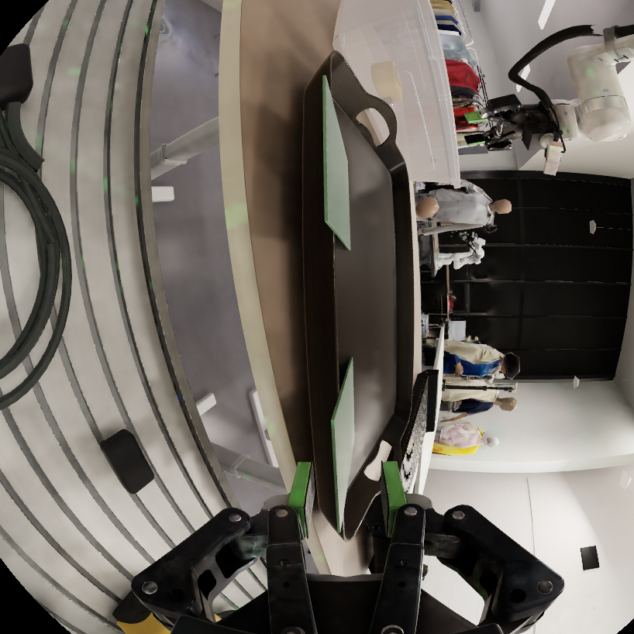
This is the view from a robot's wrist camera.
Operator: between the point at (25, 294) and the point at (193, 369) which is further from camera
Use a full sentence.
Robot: Seen from the camera, of the point at (25, 294) and the point at (193, 369) the further one is the point at (193, 369).
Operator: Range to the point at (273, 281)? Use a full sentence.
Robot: The point at (273, 281) appears at a camera distance of 16.0 cm.
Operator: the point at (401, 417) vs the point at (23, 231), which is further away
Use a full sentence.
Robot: Given the point at (401, 417) and the point at (23, 231), the farther one from the lens is the point at (401, 417).
